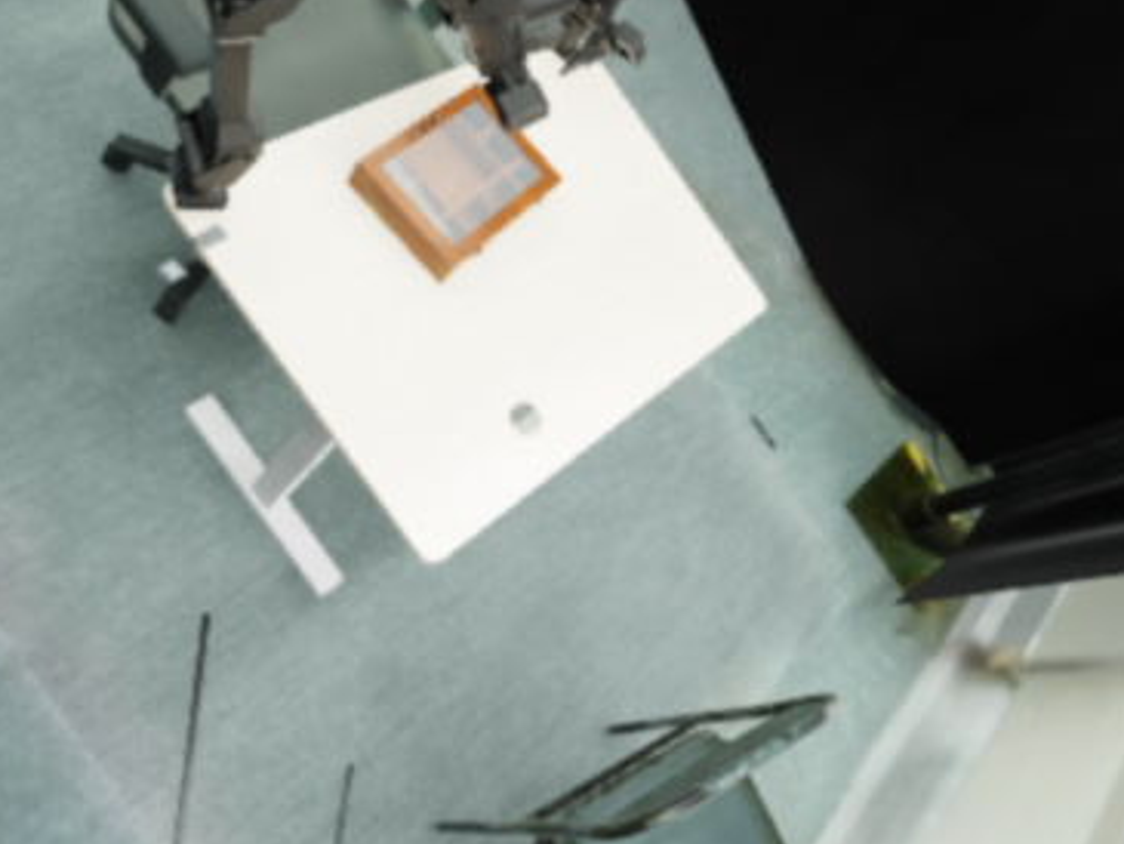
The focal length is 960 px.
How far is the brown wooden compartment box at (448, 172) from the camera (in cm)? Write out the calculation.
Physical size ≈ 19.9 cm
Opposite edges: (410, 126), (501, 235)
Apparent size = √((501 - 410)² + (235 - 126)²) = 142 px
Distance = focal length · physical size / apparent size = 960 · 19.9 / 142 = 134.5 cm
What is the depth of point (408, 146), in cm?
135.0
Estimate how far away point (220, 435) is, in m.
1.819
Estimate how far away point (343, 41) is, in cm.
160.7
